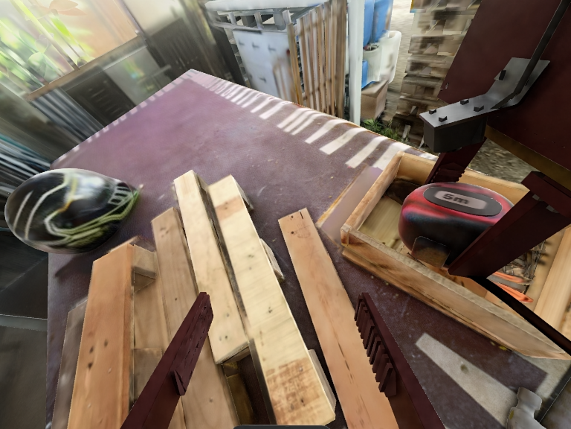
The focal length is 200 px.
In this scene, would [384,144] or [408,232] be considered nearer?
[408,232]

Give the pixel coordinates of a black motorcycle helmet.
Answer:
(43, 220)

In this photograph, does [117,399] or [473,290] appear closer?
[117,399]

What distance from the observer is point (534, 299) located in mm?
317

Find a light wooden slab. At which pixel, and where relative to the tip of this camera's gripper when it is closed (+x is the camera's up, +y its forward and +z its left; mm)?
(286, 360), offset (-171, 182, -3)

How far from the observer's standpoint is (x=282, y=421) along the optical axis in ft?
0.906

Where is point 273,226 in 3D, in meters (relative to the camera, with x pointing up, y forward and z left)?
(-0.035, 0.559, 0.035)

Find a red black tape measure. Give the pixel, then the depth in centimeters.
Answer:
[439, 212], 14.6 centimeters

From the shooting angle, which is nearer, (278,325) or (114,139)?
(278,325)

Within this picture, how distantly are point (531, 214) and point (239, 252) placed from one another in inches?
16.38

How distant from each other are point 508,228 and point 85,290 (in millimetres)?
948

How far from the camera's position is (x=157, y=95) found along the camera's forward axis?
136.6cm

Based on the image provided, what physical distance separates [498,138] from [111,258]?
622 millimetres

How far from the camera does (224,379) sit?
341mm

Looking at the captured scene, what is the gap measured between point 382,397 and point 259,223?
440mm

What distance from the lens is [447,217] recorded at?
14.2 centimetres

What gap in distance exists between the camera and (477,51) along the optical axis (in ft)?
0.435

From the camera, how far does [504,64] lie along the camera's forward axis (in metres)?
0.110

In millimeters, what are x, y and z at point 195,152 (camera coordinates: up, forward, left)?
(274, 867, 399)

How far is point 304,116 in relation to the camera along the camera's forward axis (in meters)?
0.787
